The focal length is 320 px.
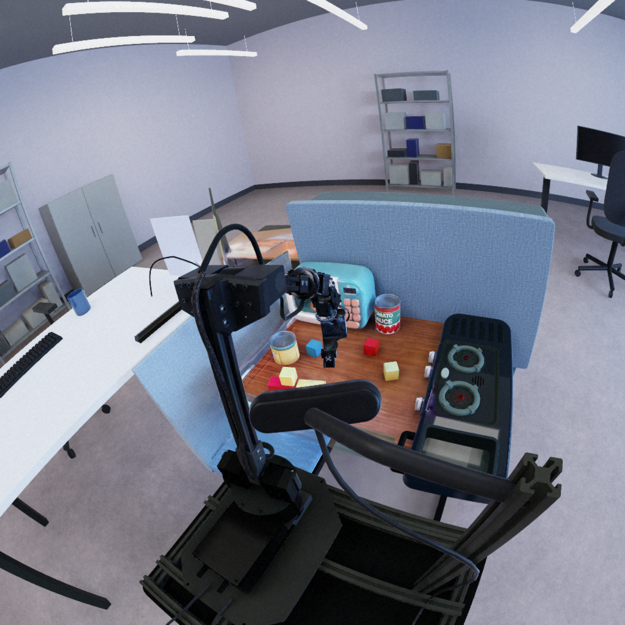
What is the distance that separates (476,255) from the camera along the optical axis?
66.9cm

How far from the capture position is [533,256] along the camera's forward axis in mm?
597

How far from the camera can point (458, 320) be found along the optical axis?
742 millimetres

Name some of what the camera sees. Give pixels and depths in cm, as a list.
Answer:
- tomato sauce can (383, 303): 80.1 cm
- black keyboard (41, 351): 91.4 cm
- mug (78, 299): 109.3 cm

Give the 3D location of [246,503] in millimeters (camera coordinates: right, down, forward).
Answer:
(-89, 259, 378)

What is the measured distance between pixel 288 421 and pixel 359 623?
0.410 meters

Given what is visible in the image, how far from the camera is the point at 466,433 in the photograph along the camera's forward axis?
48.8cm

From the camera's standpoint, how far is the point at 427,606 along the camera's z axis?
291 millimetres

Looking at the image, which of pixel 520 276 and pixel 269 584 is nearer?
pixel 269 584

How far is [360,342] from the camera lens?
80.0 cm

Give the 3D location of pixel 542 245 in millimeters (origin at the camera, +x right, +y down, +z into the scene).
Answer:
(510, -148, 573)

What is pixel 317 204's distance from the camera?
79.0 centimetres

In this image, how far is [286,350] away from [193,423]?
1.131 ft

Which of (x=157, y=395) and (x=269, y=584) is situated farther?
(x=157, y=395)

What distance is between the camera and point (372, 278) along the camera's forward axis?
816 mm

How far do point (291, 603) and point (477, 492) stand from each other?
0.386 meters

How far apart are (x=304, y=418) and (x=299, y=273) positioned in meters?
0.309
